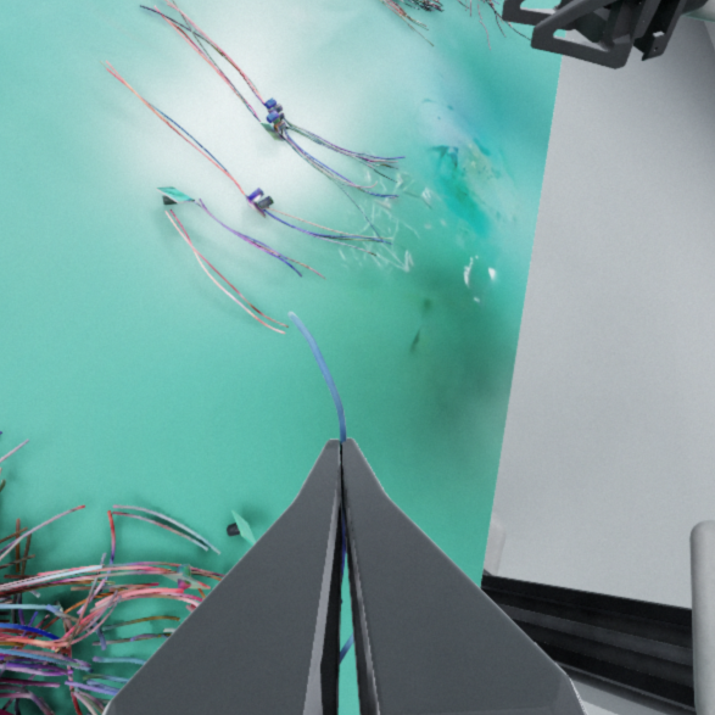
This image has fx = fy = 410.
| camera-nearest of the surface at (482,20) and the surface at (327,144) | surface at (327,144) |
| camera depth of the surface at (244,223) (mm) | 319 |
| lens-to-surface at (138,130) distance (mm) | 298 |
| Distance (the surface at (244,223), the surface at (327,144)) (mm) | 139 |
